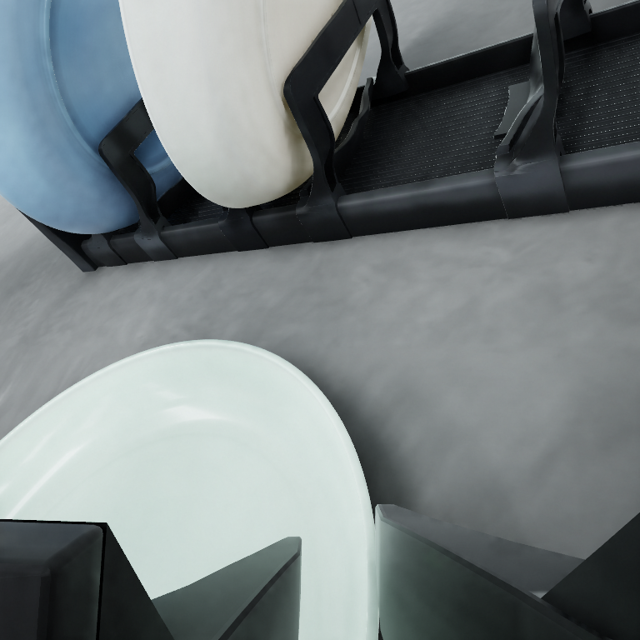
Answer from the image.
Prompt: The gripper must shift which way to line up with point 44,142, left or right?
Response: left

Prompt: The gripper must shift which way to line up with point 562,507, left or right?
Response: right

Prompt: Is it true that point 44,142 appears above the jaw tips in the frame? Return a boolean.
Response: true

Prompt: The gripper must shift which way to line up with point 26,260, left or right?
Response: left

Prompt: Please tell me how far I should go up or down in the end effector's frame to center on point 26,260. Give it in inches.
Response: up by 4.0 in

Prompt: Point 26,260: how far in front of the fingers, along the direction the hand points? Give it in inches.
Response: 14.1 in

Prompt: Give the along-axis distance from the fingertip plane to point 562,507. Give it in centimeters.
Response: 3.7 cm

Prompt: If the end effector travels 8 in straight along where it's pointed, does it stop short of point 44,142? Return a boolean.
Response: false

